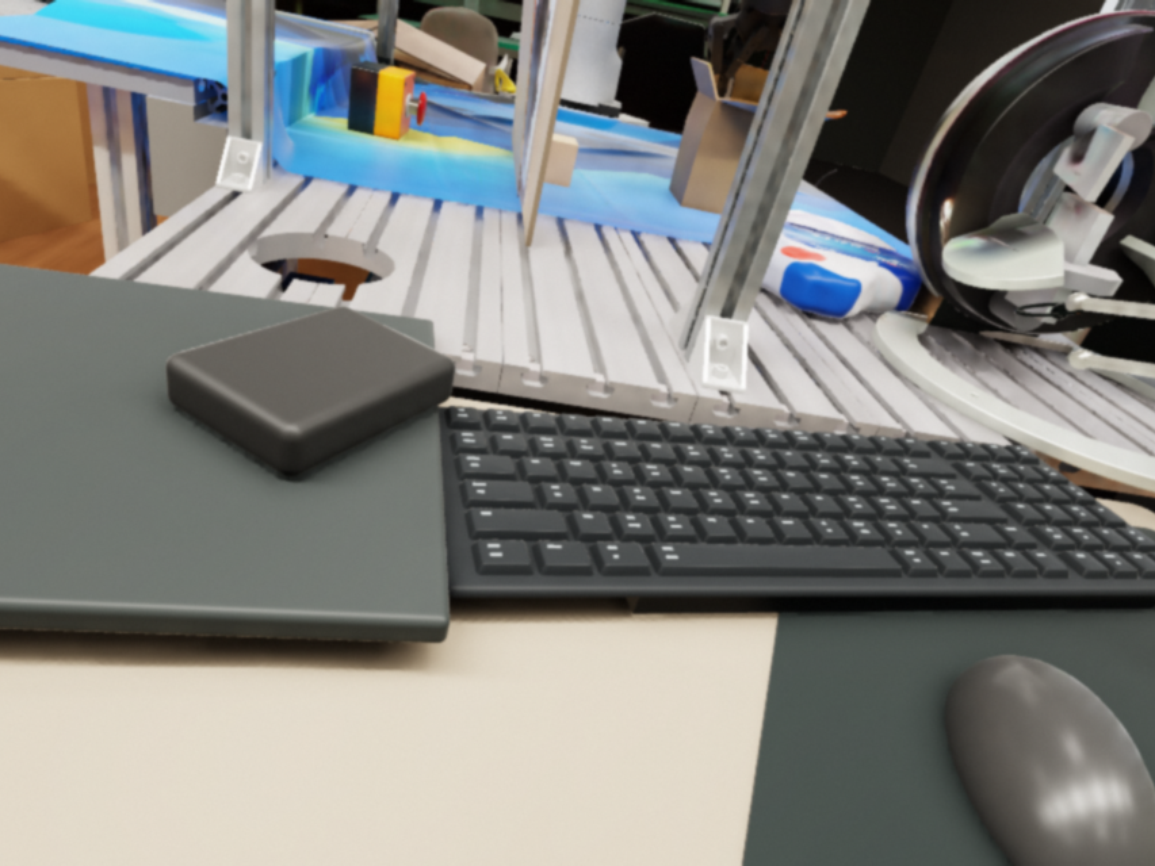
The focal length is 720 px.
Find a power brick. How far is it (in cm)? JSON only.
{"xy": [331, 380], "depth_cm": 28.8}
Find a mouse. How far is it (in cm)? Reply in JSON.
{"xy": [1105, 809], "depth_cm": 21.2}
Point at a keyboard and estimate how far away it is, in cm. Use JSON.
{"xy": [991, 517], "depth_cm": 36.2}
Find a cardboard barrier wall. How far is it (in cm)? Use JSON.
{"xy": [550, 29], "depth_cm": 63.9}
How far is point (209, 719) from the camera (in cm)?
21.0
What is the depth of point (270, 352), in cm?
29.8
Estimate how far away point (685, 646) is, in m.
0.274
